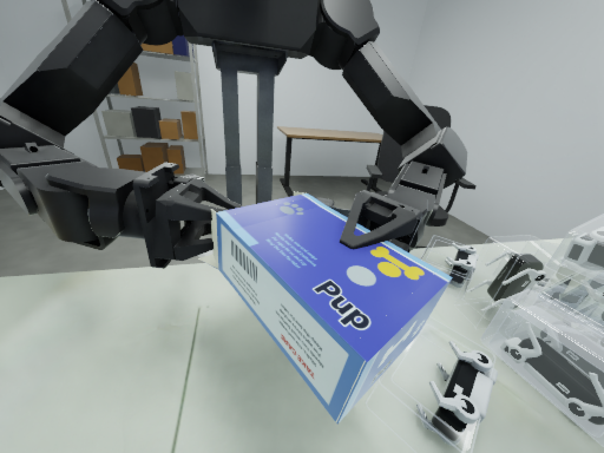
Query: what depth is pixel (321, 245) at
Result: roughly 8.1 in
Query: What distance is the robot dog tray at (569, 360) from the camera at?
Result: roughly 12.2 in
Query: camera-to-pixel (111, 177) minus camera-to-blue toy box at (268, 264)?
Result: roughly 2.8 in
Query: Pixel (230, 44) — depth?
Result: roughly 19.7 in
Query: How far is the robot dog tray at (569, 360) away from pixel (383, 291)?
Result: roughly 13.5 in
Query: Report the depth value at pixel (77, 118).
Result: roughly 17.9 in
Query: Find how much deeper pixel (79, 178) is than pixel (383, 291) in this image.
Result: roughly 2.6 in
